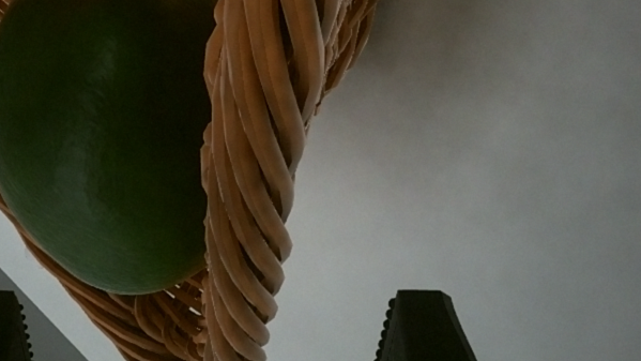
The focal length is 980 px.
Is the spot at pixel (571, 343) at a distance of less than 6 cm from the tips of the gripper fingers? Yes or no?
Answer:
No
Guess how far the spot at pixel (611, 290) is from the lens. Use cm.
Answer:
~20.6 cm
Does the spot at pixel (611, 290) lie on the left-hand or right-hand side of the gripper?
Answer:
Right
